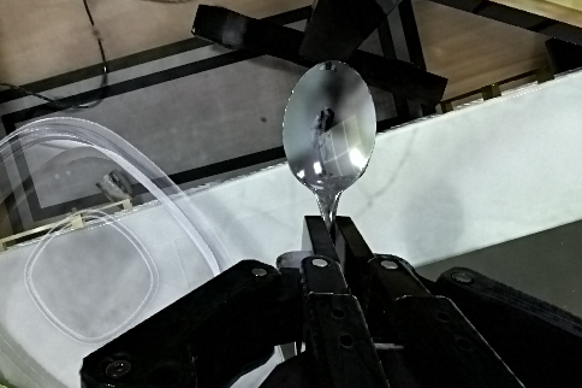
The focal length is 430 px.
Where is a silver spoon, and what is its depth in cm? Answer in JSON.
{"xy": [310, 128], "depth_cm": 17.0}
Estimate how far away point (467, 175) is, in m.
0.26
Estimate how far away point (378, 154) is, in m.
0.26
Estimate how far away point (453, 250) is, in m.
0.26
